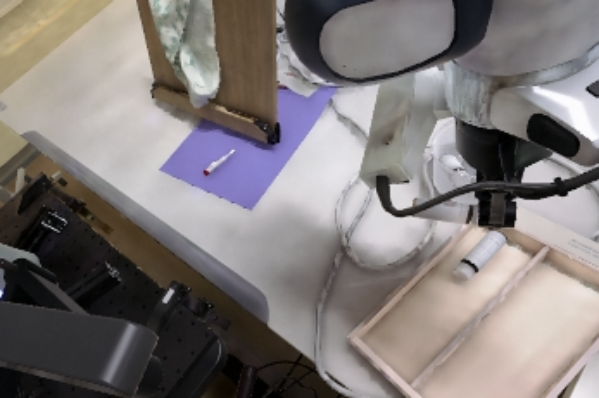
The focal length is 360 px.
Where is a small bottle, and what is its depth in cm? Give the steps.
Pixel: (475, 264)
Endpoints: (457, 277), (502, 232)
Size in the image = √((502 − 457)² + (277 − 232)²) = 64 px
Actual size ≈ 8.1 cm
Depth = focal length × actual size ÷ size in the image = 360 × 8.1 ÷ 64 = 45.6 cm
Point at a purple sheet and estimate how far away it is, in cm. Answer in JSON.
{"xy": [225, 180], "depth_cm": 69.2}
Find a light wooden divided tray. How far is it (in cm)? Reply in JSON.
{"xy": [530, 350], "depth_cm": 40.2}
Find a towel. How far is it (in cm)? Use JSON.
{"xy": [182, 12], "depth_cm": 64.9}
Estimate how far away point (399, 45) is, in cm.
19.6
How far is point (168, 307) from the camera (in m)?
0.509
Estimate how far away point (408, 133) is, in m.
0.272
